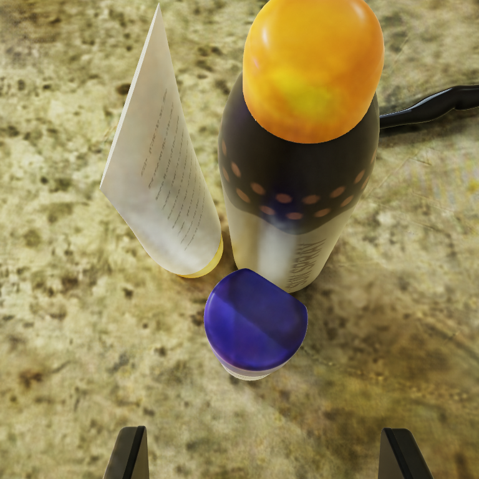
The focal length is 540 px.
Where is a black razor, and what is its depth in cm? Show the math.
Position in the image: (437, 105)
Edges: (426, 96), (433, 120)
Size in the image = √((433 − 426)² + (120 − 96)²) = 25 px
Physical size ≈ 1.5 cm
Distance = focal length × physical size ÷ size in the image = 540 × 1.5 ÷ 25 = 32.4 cm
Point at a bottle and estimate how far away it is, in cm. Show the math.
Position in the image: (300, 208)
Edges: (217, 139), (377, 149)
Size in the image = √((377 − 217)² + (149 − 139)²) = 160 px
Physical size ≈ 4.7 cm
Distance = focal length × physical size ÷ size in the image = 540 × 4.7 ÷ 160 = 15.9 cm
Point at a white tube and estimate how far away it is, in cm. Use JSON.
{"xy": [139, 158], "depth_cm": 16.2}
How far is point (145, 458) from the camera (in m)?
0.134
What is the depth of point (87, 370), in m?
0.286
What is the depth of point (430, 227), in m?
0.308
